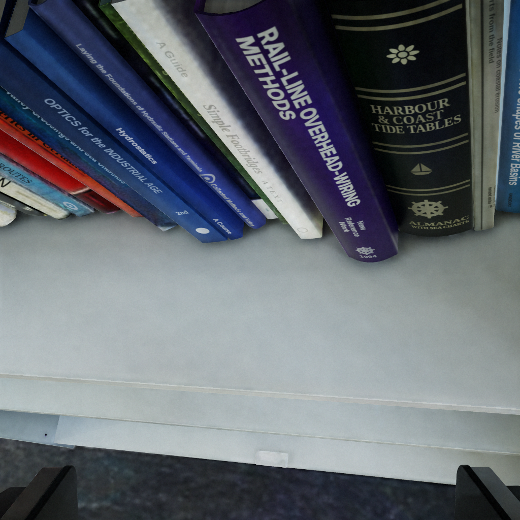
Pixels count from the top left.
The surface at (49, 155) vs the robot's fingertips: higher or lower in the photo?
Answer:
higher
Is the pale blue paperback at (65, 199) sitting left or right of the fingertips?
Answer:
left
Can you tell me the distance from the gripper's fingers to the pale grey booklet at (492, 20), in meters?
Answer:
0.20 meters
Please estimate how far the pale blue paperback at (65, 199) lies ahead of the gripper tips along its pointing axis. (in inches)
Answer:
13 inches
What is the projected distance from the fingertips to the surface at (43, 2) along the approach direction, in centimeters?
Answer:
12 centimeters
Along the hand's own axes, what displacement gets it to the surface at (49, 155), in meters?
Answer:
0.15 meters to the left, then 0.10 meters up, then 0.27 meters forward
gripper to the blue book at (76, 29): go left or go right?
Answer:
left
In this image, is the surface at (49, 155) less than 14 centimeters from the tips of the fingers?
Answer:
no
